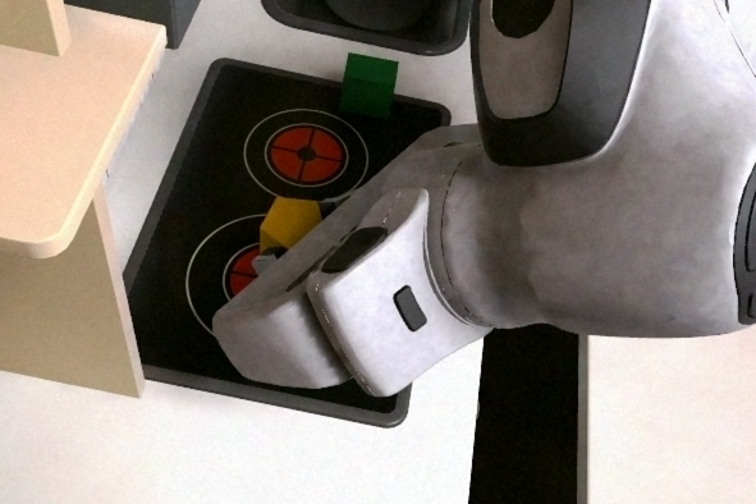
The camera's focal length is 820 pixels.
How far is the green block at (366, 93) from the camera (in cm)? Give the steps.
Actual span: about 4.4 cm
Endpoints: (363, 115), (373, 57)
Span in the image = sqrt((373 - 363)^2 + (115 - 57)^2) = 59 px
Depth = focal length * actual span / span in the image = 820 * 4.4 / 59 = 61.2 cm
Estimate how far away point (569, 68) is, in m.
0.297
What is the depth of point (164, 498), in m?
0.448
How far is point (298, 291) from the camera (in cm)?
37.0
